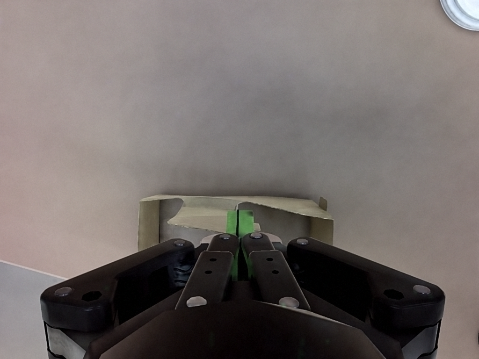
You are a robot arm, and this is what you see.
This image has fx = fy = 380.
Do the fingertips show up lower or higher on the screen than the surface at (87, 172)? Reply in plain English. In the image, the fingertips appear lower than the surface at (87, 172).
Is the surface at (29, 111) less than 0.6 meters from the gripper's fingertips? Yes.
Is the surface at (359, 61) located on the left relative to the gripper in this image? No.
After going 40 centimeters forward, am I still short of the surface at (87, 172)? No.
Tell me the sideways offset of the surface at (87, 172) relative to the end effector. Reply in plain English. To line the gripper up with the surface at (87, 172), it needs to move 168 millimeters left.
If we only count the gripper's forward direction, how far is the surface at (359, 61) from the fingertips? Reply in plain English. Counting only the direction the gripper points, the surface at (359, 61) is ahead of the jaw tips by 218 millimeters.
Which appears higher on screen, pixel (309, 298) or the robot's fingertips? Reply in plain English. In the frame, the robot's fingertips appear higher than pixel (309, 298).
